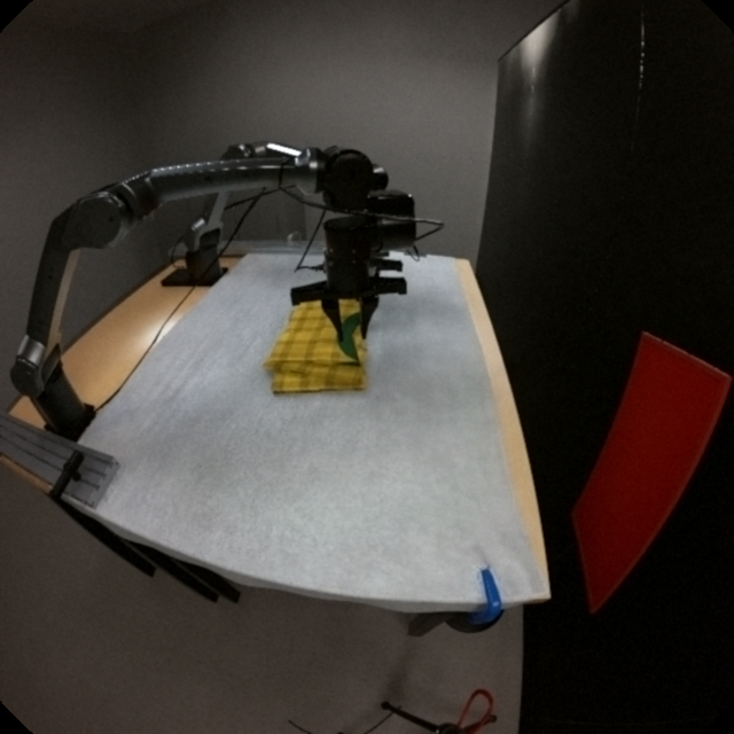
Between the surface at (252, 429) and the surface at (366, 531), the one lying at greater depth is the surface at (252, 429).
The distance separating the surface at (431, 622) and the surface at (252, 429) is roughly 566 mm.
From the lens, the surface at (431, 622) is about 584 mm away.
The camera is separated from the surface at (172, 572) by 638 mm.
Of the surface at (250, 705) and the surface at (487, 290), the one farther from the camera is the surface at (487, 290).
The camera depth at the surface at (491, 443) is 432 mm.
